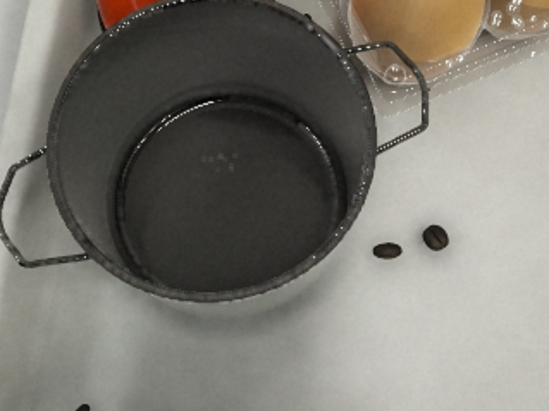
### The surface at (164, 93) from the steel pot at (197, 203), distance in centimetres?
Roughly 4.3 centimeters

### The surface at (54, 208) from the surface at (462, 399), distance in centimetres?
Roughly 16.1 centimeters

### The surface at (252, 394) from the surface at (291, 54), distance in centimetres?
Roughly 11.8 centimeters

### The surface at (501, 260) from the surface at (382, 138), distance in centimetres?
Roughly 6.3 centimeters

